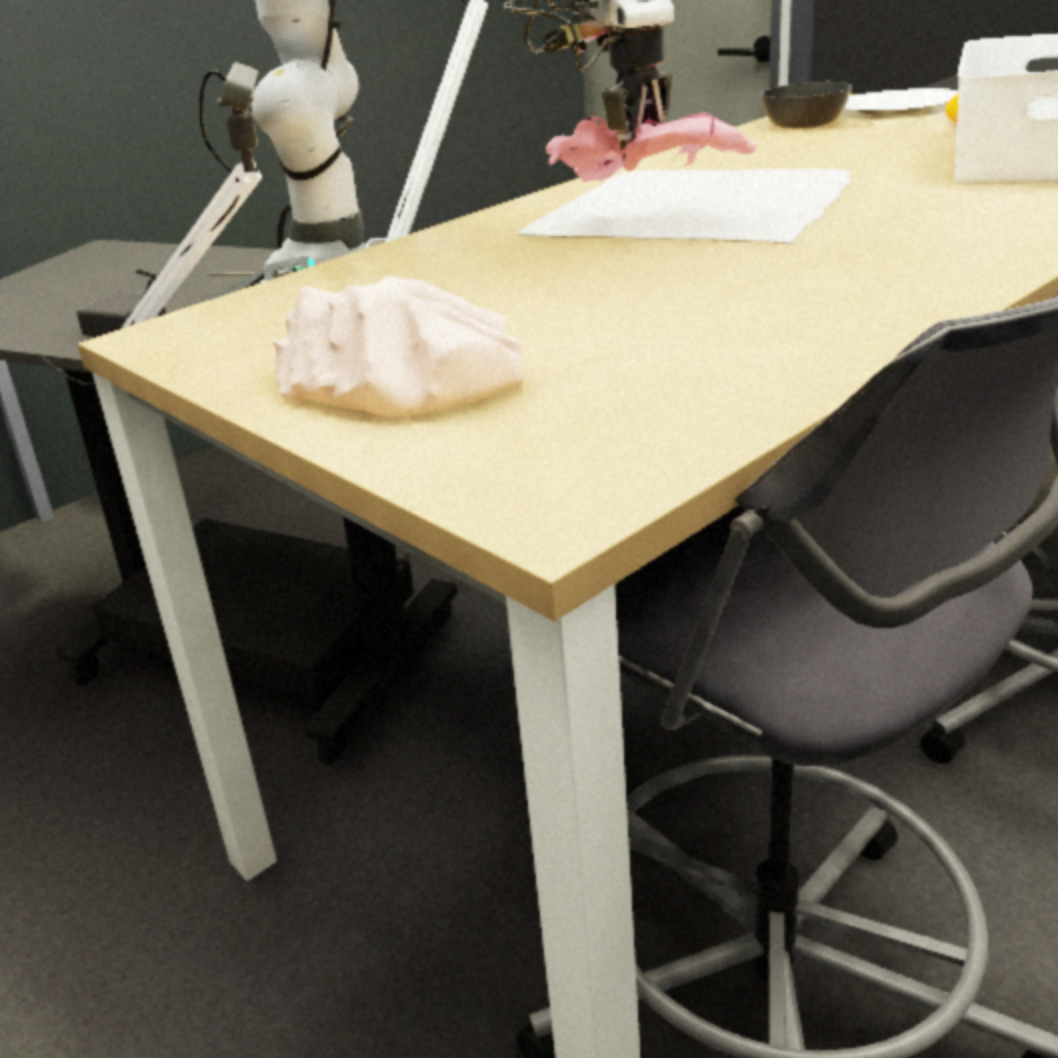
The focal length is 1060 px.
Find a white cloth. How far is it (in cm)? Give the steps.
Pixel: (639, 193)
Opposite edges: (562, 207), (828, 207)
Span in pixels = 828 - 562 = 266 px
Actual span ≈ 41.8 cm
Depth = focal length × actual span / span in pixels = 1060 × 41.8 / 266 = 166.6 cm
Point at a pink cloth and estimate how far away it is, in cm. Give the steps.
Pixel: (605, 149)
Opposite edges: (550, 157), (729, 124)
Span in pixels = √((729 - 550)² + (157 - 124)²) = 182 px
Actual span ≈ 25.4 cm
Depth = focal length × actual span / span in pixels = 1060 × 25.4 / 182 = 147.9 cm
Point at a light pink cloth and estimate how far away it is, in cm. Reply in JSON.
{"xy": [349, 345], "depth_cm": 111.5}
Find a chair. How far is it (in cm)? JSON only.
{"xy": [919, 603], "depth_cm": 90.6}
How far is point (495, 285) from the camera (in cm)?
144.9
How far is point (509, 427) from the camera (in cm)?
103.5
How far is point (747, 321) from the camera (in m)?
1.21
